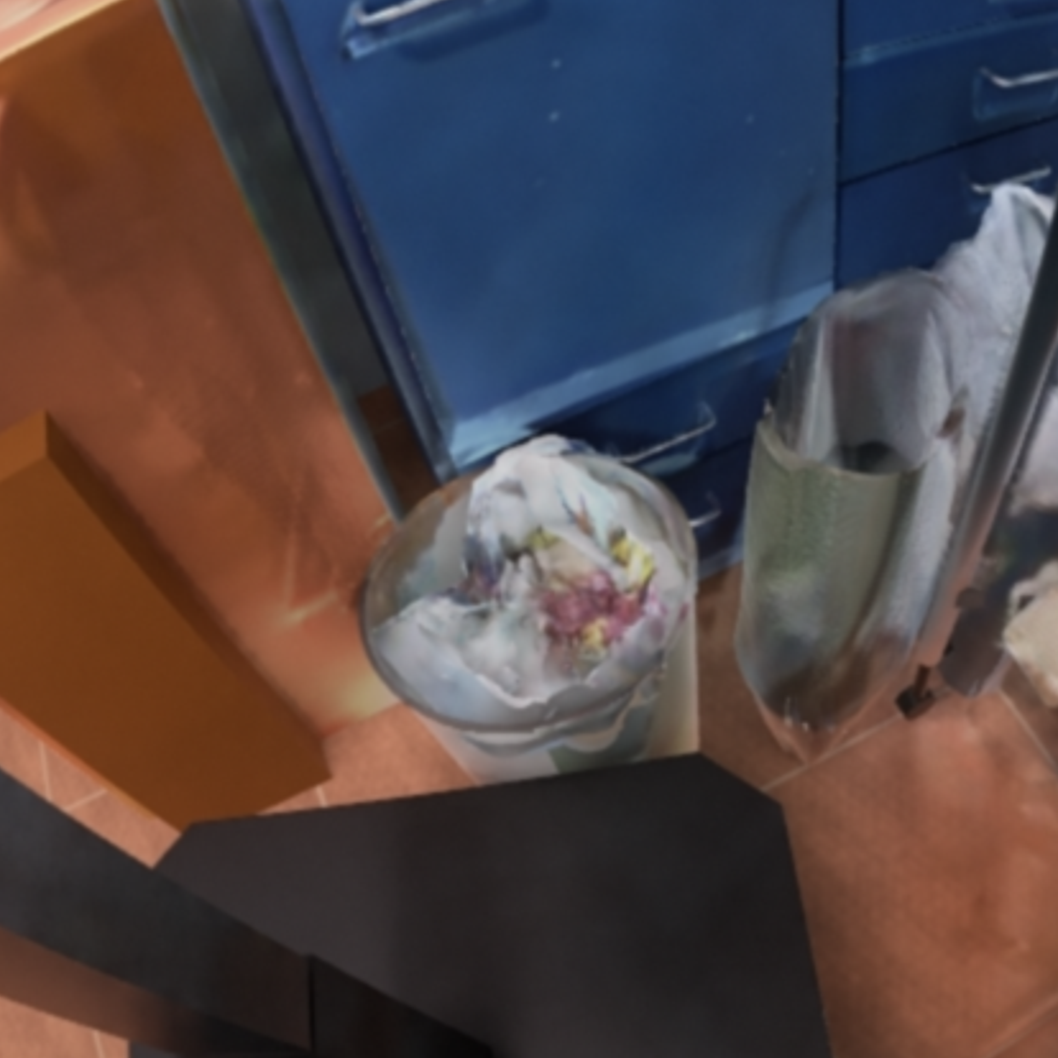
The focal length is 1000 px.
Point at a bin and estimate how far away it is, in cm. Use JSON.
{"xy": [525, 678], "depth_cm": 86.7}
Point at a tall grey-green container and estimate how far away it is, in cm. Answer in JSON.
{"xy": [831, 583], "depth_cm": 74.2}
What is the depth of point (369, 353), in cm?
145.3
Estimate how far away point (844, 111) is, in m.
0.778
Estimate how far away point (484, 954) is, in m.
0.773
